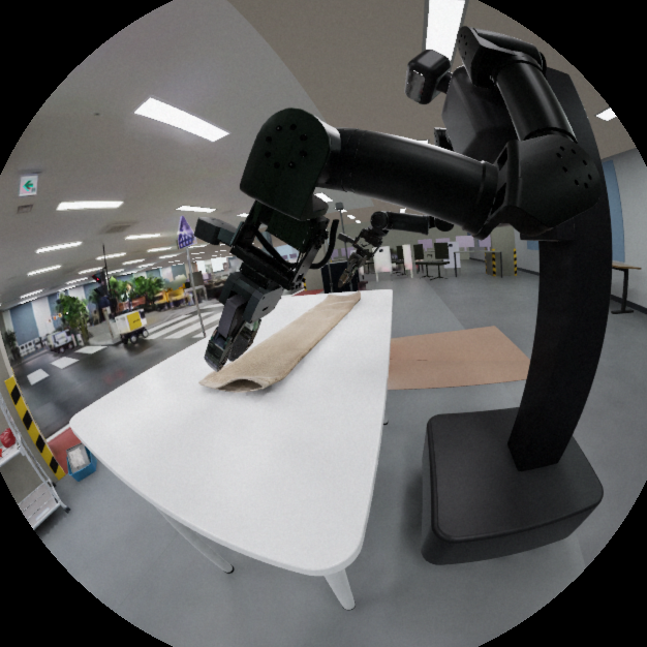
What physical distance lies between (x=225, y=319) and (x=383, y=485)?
3.435 feet

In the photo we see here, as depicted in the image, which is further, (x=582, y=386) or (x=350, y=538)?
(x=582, y=386)

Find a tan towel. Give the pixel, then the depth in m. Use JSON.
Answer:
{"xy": [266, 368], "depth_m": 0.470}

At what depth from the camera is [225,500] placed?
18.5 centimetres

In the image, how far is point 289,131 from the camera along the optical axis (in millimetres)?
164

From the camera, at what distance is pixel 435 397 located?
4.895ft

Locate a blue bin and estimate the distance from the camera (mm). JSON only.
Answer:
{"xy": [82, 460], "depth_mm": 918}

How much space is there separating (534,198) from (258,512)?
1.134 feet

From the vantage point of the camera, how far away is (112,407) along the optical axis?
13.79 inches

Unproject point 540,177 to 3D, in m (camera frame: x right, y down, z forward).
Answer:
(0.167, -0.113, 0.113)

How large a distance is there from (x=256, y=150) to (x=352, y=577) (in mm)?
1101

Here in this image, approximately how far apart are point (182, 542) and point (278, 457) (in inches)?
41.66

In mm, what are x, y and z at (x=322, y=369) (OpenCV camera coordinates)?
(-1, 85, 452)

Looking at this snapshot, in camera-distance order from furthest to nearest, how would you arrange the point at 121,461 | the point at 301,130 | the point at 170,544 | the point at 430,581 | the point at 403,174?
the point at 170,544 → the point at 430,581 → the point at 121,461 → the point at 403,174 → the point at 301,130

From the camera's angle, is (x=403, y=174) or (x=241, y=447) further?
(x=241, y=447)

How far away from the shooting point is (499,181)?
0.147 metres

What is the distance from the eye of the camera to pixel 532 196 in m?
0.118

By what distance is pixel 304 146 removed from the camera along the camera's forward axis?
6.62 inches

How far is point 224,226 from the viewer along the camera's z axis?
0.991 ft
